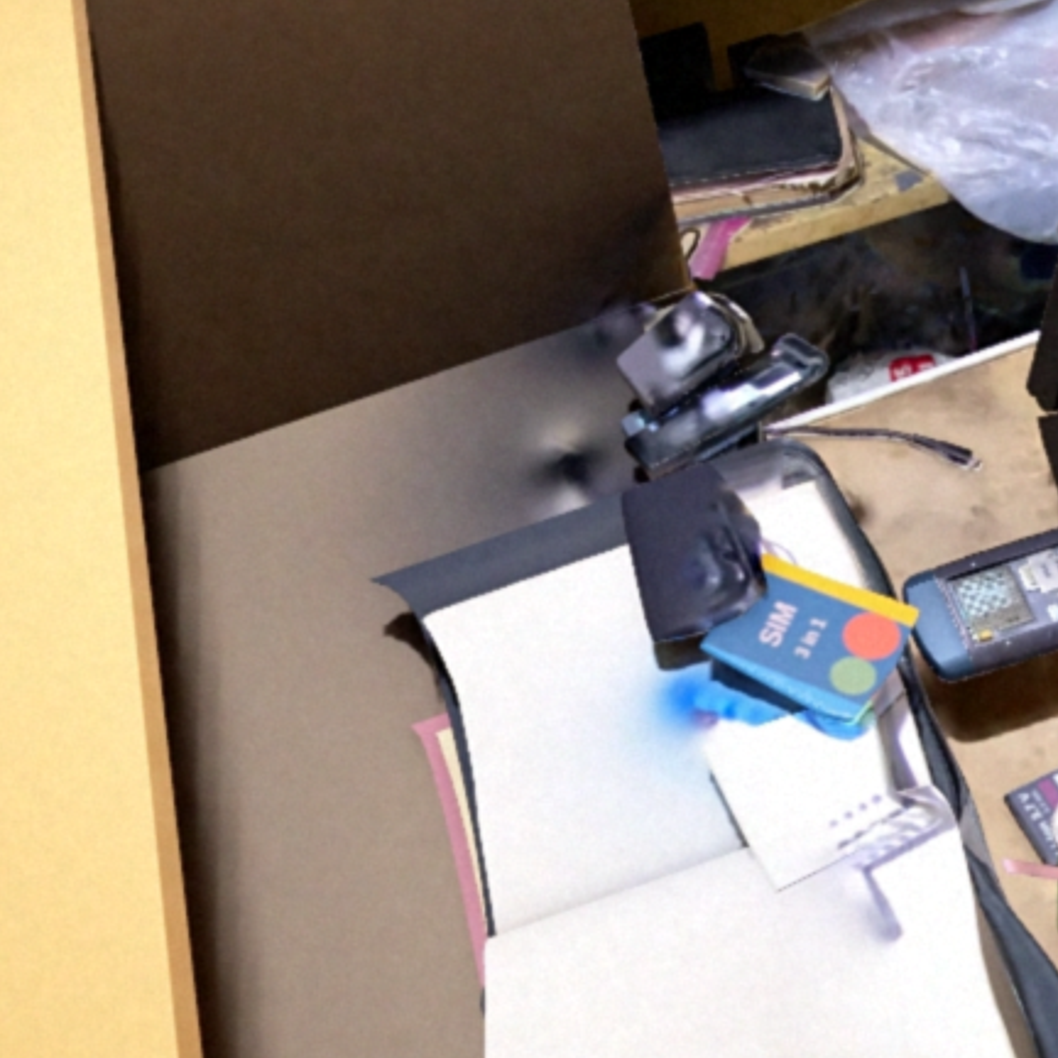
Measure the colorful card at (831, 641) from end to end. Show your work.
True span ≈ 6.0 cm
Edge pixels: (758, 602), (889, 673)
Span in the image = sqrt((889 - 758)^2 + (673 - 602)^2) = 149 px
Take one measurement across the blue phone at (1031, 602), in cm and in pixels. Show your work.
True span ≈ 5.9 cm
Edge pixels: (1012, 541), (1047, 653)
Span in the image = sqrt((1047 - 1012)^2 + (653 - 541)^2) = 117 px
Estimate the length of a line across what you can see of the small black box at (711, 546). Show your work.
True span ≈ 5.4 cm
Edge pixels: (632, 564), (761, 535)
Span in the image = sqrt((761 - 632)^2 + (564 - 535)^2) = 132 px
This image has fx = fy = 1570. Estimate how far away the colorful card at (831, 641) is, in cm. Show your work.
Depth = focal length * true span / span in the image = 1570 * 6.0 / 149 = 63.2 cm
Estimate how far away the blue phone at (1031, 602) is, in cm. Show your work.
Depth = focal length * true span / span in the image = 1570 * 5.9 / 117 = 79.2 cm
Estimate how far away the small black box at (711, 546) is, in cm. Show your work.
Depth = focal length * true span / span in the image = 1570 * 5.4 / 132 = 64.2 cm
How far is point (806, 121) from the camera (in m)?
1.149
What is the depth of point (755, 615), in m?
0.617
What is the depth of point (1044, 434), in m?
0.789
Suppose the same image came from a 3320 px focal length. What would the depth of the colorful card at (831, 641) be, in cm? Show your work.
Depth = focal length * true span / span in the image = 3320 * 6.0 / 149 = 133.7 cm
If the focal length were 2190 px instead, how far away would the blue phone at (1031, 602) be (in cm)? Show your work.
Depth = focal length * true span / span in the image = 2190 * 5.9 / 117 = 110.4 cm
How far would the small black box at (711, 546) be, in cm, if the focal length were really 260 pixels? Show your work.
Depth = focal length * true span / span in the image = 260 * 5.4 / 132 = 10.6 cm
